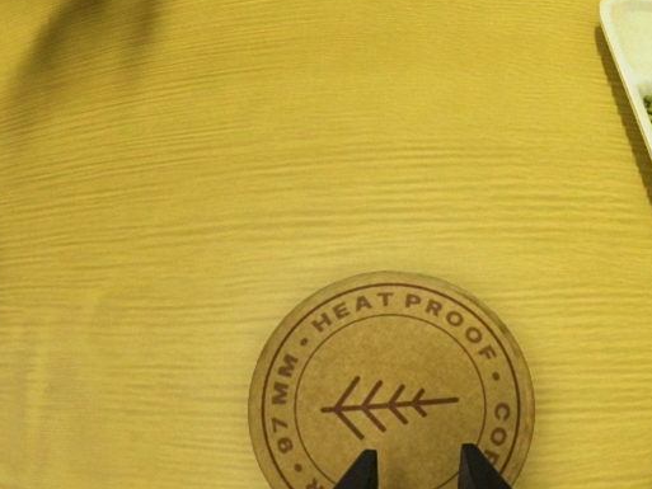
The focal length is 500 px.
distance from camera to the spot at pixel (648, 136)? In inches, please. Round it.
Roughly 7in.

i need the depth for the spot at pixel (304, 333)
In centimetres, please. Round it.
It's 17cm away.

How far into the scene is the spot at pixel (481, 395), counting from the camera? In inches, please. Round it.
Maybe 6in.

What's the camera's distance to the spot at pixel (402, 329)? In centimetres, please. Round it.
About 16cm from the camera.

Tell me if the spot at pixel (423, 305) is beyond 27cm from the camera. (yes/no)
No

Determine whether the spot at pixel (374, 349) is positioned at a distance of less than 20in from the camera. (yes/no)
Yes

